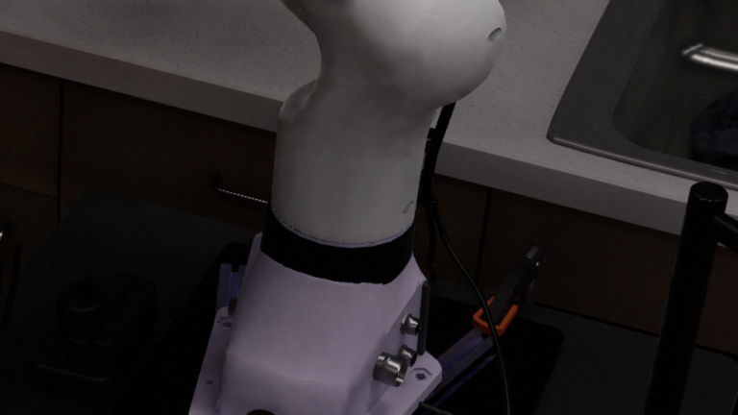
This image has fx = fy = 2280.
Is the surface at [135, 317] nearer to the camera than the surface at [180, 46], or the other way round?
the surface at [135, 317]
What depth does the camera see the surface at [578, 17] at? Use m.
approx. 2.32 metres
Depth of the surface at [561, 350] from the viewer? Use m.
approx. 1.91 metres
